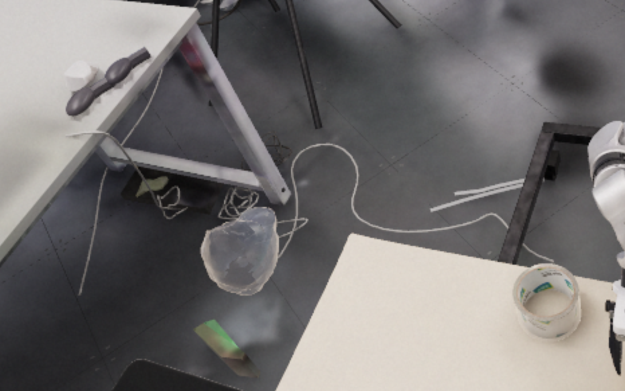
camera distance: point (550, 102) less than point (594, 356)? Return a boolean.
False
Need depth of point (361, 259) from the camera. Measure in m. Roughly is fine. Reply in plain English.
Looks like 1.2m.
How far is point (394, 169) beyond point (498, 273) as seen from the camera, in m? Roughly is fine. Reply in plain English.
by 1.3m
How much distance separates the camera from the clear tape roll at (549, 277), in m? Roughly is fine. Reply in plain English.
Approximately 1.0m.
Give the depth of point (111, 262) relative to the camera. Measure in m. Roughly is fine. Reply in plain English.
Maybe 2.5m.
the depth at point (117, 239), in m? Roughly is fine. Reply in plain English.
Depth: 2.5m.
